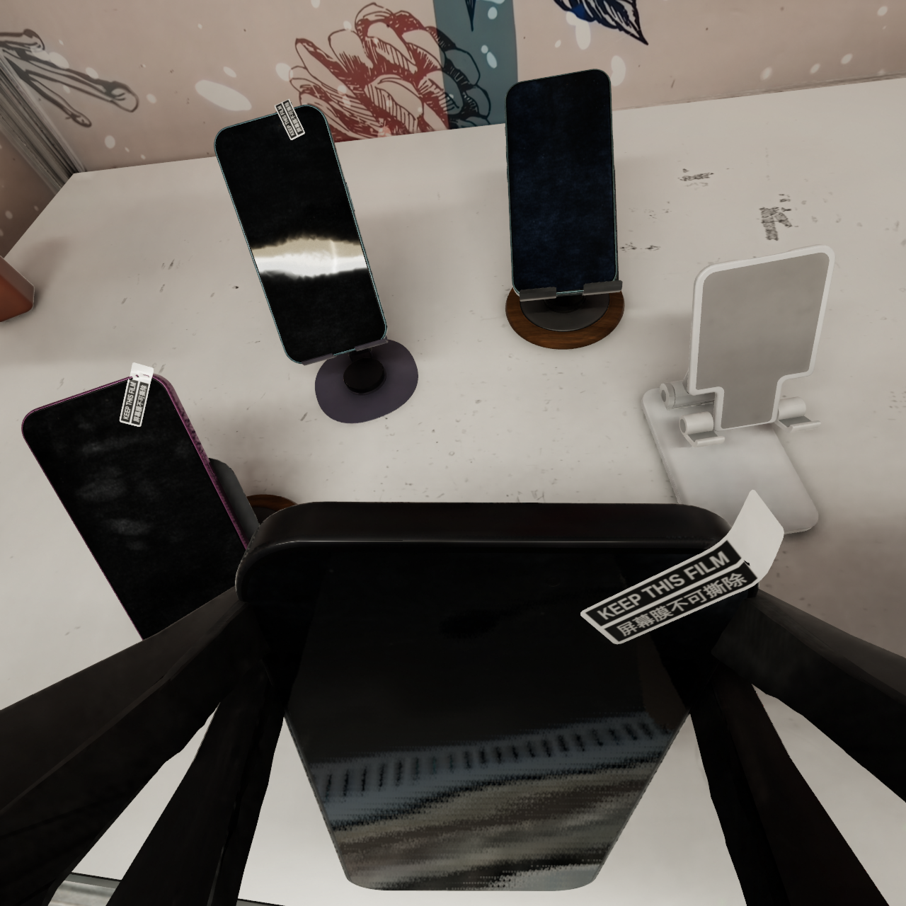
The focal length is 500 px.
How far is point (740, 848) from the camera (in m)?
0.070
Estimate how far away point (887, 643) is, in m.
0.257
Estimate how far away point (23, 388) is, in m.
0.456
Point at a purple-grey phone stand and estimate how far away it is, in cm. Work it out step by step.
Position in the image: (382, 370)
Endpoints: (316, 396), (416, 366)
Size in pixels = √((416 - 316)² + (396 - 366)²) = 104 px
True size ≈ 8.4 cm
Distance from the camera = focal length × true size / size in pixels = 500 × 8.4 / 104 = 40.4 cm
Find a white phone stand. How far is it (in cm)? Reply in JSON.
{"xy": [717, 427], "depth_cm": 28.5}
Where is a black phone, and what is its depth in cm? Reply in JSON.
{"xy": [456, 679], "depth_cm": 7.9}
